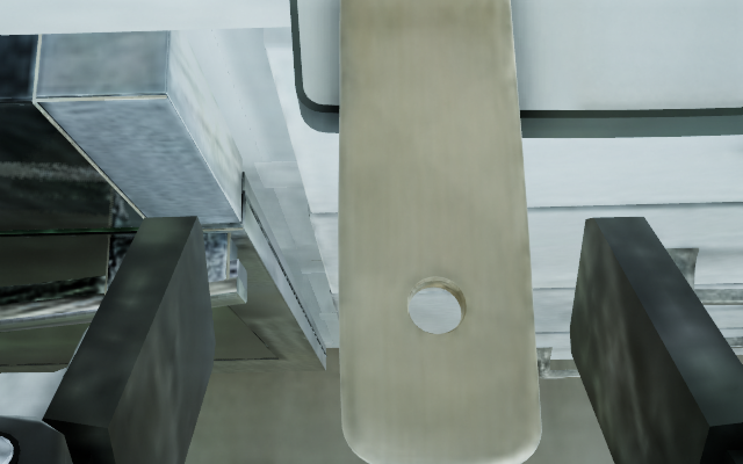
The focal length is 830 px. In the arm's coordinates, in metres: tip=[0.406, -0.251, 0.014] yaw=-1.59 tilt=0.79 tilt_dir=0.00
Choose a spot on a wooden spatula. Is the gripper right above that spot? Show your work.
Wooden spatula: at (454, 209)
Spot straight below the gripper: (391, 286)
Offset right in the image ~ 0.009 m
Offset up in the image ~ 0.011 m
Image right, in the arm's axes = (cos(yaw), sin(yaw)) = (cos(-1.59), sin(-1.59)) = (-0.019, -1.000)
Image up, in the arm's axes = (-sin(yaw), cos(yaw)) = (1.000, -0.019)
Move = offset right * image right + offset up * image up = 0.009 * (-0.019, -1.000) + 0.011 * (1.000, -0.019) = (0.011, -0.009) m
Goal = tip + move = (0.406, -0.251) + (0.011, -0.009) = (0.417, -0.260) m
Length of the move = sqrt(0.011**2 + (-0.009)**2) = 0.014 m
Lined up (within 0.02 m)? 0.014 < 0.02, so yes
